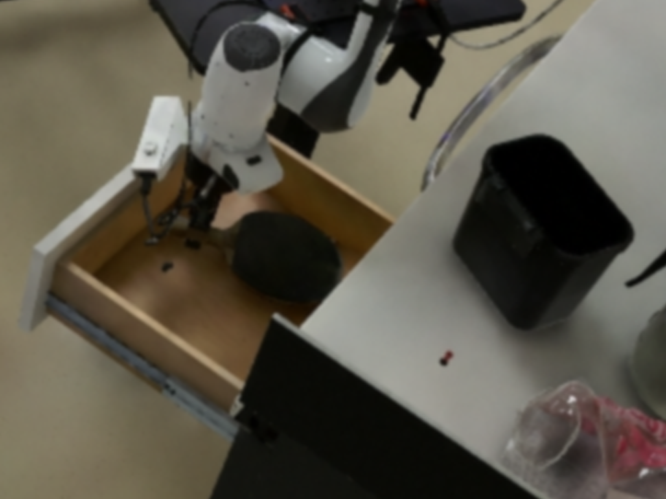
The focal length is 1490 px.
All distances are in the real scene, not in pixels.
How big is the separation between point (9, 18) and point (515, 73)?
1.371 m

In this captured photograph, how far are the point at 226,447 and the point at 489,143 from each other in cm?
88.3

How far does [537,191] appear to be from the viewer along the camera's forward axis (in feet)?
6.274

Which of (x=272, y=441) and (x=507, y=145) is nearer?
(x=272, y=441)

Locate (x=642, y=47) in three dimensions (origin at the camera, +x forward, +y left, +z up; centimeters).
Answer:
(233.5, -48.1, 31.4)

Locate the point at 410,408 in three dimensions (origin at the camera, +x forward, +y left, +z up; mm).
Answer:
(1538, -80, -164)

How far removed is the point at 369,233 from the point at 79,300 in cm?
43.5

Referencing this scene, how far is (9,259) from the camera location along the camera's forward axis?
2.824m

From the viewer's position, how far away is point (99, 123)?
3127 mm

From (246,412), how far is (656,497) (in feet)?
1.561

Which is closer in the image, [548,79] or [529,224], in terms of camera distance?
[529,224]

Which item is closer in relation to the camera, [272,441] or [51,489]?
[272,441]

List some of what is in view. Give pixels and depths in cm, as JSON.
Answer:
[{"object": "black bin", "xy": [553, 254], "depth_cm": 174.0}, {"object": "black paddle", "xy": [281, 259], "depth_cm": 201.5}, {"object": "plastic bag", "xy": [548, 419], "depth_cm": 161.2}]

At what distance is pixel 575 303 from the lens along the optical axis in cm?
185.2

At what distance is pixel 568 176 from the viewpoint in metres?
1.862

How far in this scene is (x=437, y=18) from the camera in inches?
91.39

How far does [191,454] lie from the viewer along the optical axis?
104.35 inches

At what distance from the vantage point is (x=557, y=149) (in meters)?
1.866
